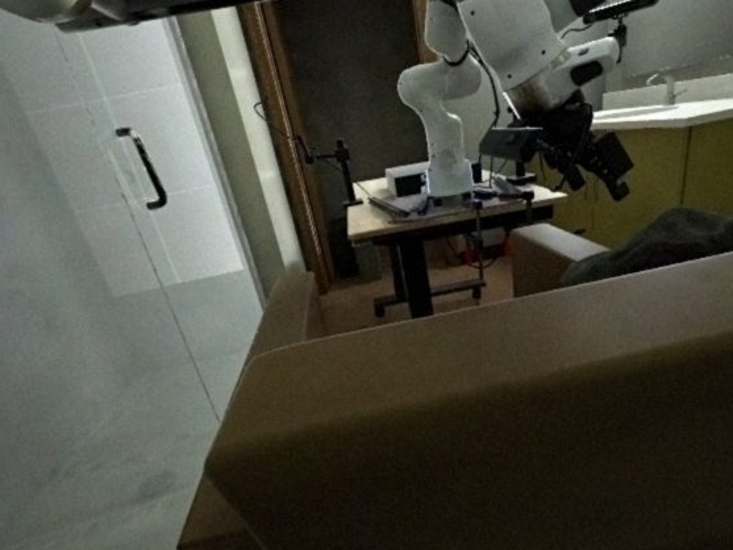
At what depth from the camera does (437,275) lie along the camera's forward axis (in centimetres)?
248.4

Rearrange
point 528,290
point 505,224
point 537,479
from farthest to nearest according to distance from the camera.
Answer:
point 505,224 → point 528,290 → point 537,479

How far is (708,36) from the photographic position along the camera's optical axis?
1546mm

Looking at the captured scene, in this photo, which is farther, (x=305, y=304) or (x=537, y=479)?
(x=305, y=304)

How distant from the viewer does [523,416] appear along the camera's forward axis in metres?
0.24

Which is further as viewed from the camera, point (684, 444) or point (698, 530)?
point (698, 530)

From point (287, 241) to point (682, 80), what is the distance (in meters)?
2.19

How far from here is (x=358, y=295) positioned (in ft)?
7.99

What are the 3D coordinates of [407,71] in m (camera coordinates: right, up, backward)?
(0.117, 0.588, -1.000)

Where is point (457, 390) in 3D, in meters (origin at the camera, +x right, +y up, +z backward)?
(0.059, -0.075, -0.237)

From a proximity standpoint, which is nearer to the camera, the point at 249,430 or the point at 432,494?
the point at 249,430

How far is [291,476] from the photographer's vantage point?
0.24 metres

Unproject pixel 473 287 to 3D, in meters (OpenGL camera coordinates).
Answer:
(0.605, -0.065, -2.025)

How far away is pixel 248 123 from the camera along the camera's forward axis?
1.64 meters

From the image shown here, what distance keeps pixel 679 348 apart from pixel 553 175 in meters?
2.15

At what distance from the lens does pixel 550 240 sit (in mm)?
853

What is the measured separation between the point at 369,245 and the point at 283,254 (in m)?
0.78

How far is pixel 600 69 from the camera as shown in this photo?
39.9 centimetres

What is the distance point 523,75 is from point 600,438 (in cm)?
40.7

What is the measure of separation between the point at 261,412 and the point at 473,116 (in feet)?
7.74

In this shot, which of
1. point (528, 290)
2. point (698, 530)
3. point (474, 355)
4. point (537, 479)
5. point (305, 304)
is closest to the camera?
point (474, 355)

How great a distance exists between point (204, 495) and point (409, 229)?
842 mm

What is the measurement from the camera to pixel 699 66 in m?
1.62
